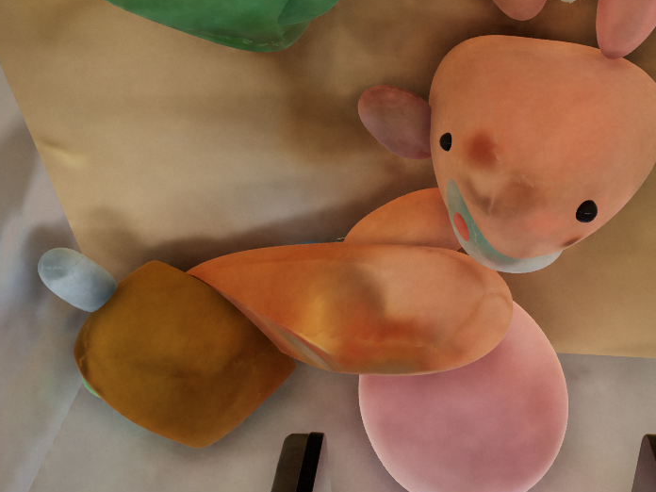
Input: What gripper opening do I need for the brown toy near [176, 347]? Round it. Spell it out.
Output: Three centimetres
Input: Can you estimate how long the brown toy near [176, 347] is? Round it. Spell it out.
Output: Five centimetres
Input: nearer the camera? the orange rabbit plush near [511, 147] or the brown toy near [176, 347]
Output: The orange rabbit plush
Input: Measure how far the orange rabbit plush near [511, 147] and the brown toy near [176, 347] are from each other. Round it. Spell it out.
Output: Eight centimetres
